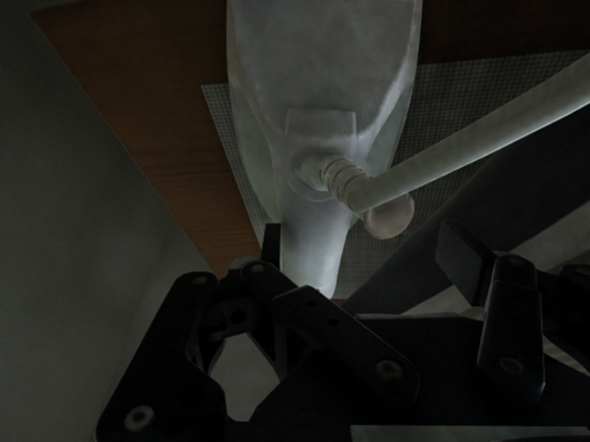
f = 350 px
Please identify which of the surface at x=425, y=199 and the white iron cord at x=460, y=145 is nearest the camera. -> the white iron cord at x=460, y=145
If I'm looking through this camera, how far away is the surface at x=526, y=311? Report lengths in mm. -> around 88 mm
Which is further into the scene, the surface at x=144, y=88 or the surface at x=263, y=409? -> the surface at x=144, y=88
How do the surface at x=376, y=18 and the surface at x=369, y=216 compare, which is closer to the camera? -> the surface at x=369, y=216
